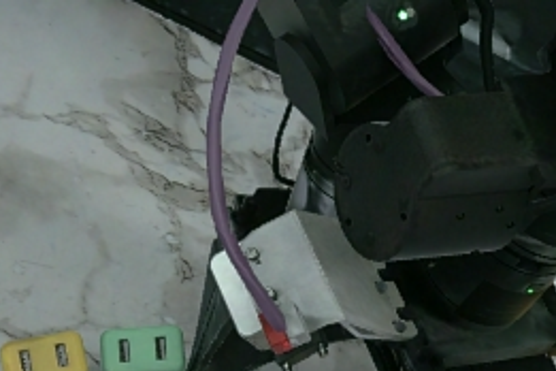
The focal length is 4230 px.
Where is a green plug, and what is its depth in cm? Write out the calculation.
Position in the image: (131, 352)
Edge pixels: (102, 370), (184, 364)
Apparent size = √((184 - 102)² + (370 - 364)²) = 82 px
True size ≈ 4.1 cm
Depth = focal length × true size / apparent size = 4230 × 4.1 / 82 = 211.5 cm
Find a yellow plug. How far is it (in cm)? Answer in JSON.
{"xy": [39, 361], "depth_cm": 208.9}
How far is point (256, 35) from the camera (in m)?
2.250
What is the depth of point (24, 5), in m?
2.251
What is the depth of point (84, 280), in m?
2.192
